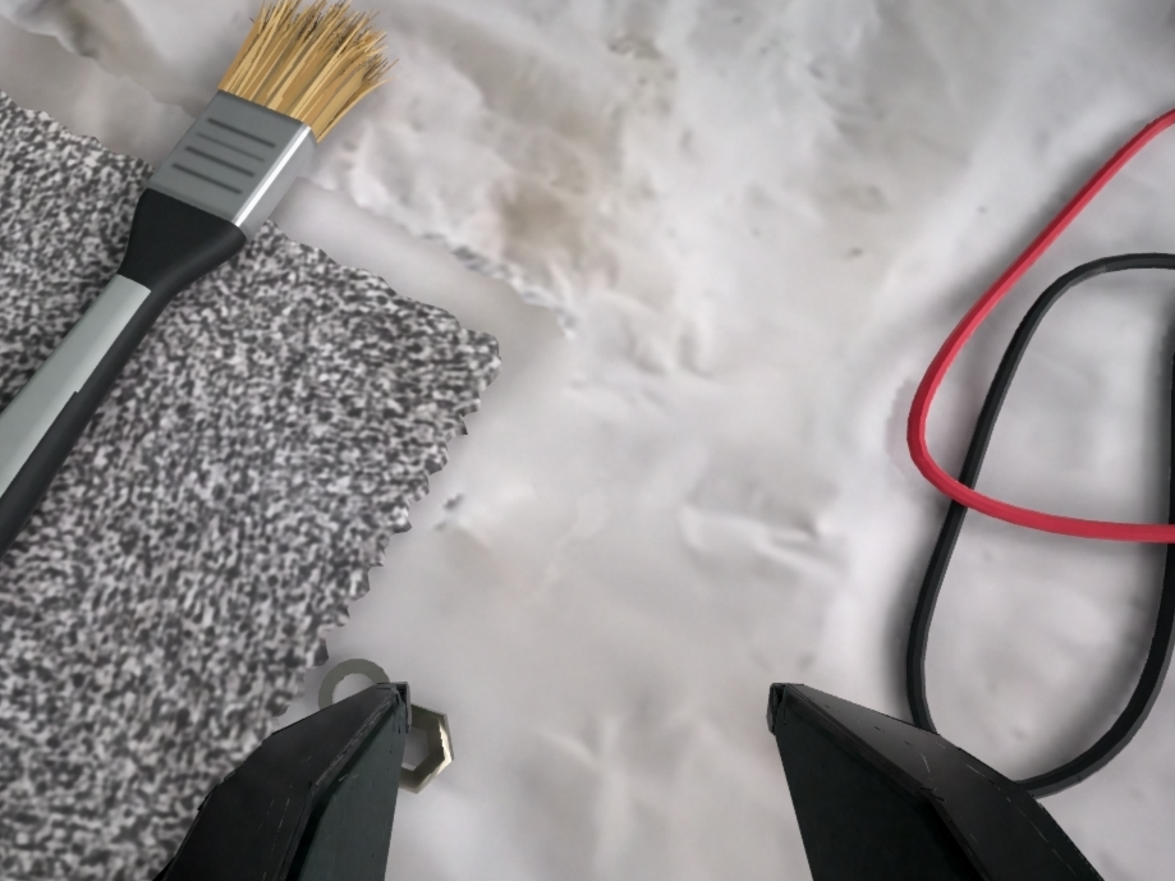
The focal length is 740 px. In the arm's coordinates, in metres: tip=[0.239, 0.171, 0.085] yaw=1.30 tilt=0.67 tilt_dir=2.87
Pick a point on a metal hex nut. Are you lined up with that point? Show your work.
Metal hex nut: pixel (443, 743)
Going straight down, the gripper lands at: (568, 700)
Error right in the image ≈ -0.022 m
Error up in the image ≈ -0.007 m
Image right, in the arm's axes = (cos(yaw), sin(yaw)) = (cos(1.30), sin(1.30)) = (0.267, 0.964)
Image up, in the arm's axes = (-sin(yaw), cos(yaw)) = (-0.964, 0.267)
Move = error right × image right + error up × image up = -0.022 × (0.267, 0.964) + (-0.007) × (-0.964, 0.267) = (0.001, -0.023) m
New position = tip + move = (0.239, 0.171) + (0.001, -0.023) = (0.240, 0.148) m
Length of the move = √(0.001² + (-0.023)²) = 0.023 m
Lined up (within 0.02 m)? 0.023 ≥ 0.02, so no
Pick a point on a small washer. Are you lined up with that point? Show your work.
Small washer: pixel (349, 666)
Going straight down, the gripper lands at: (568, 700)
Error right in the image ≈ -0.040 m
Error up in the image ≈ 0.006 m
Image right, in the arm's axes = (cos(yaw), sin(yaw)) = (cos(1.30), sin(1.30)) = (0.267, 0.964)
Image up, in the arm's axes = (-sin(yaw), cos(yaw)) = (-0.964, 0.267)
Move = error right × image right + error up × image up = -0.040 × (0.267, 0.964) + 0.006 × (-0.964, 0.267) = (-0.016, -0.037) m
New position = tip + move = (0.239, 0.171) + (-0.016, -0.037) = (0.223, 0.134) m
Length of the move = √((-0.016)² + (-0.037)²) = 0.040 m
Lined up (within 0.02 m)? 0.040 ≥ 0.02, so no
